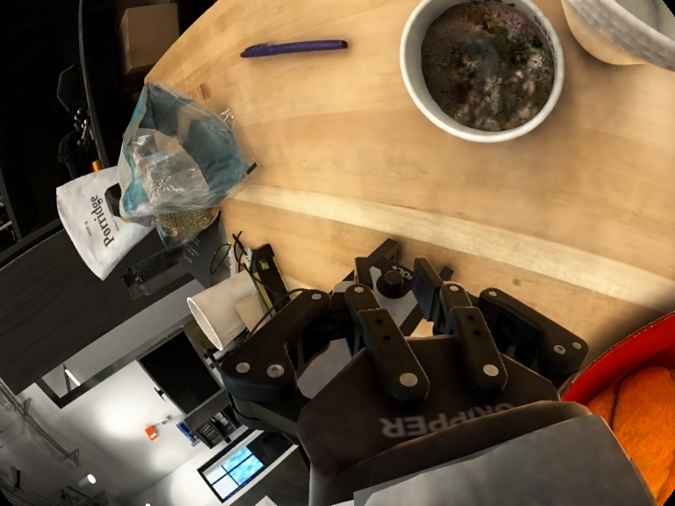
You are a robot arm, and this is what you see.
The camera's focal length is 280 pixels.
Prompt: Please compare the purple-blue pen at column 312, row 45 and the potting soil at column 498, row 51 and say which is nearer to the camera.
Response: The potting soil, it seems.

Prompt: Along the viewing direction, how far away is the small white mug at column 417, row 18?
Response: The camera is 10 centimeters from the small white mug at column 417, row 18.

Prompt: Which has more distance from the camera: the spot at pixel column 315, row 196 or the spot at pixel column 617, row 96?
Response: The farther one is the spot at pixel column 315, row 196.

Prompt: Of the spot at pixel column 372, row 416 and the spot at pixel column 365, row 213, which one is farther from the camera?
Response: I'd go with the spot at pixel column 365, row 213.

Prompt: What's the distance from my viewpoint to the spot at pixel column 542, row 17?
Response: The spot at pixel column 542, row 17 sits about 6 centimeters away.

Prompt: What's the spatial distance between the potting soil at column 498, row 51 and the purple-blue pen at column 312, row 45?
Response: Roughly 15 centimeters in a straight line.

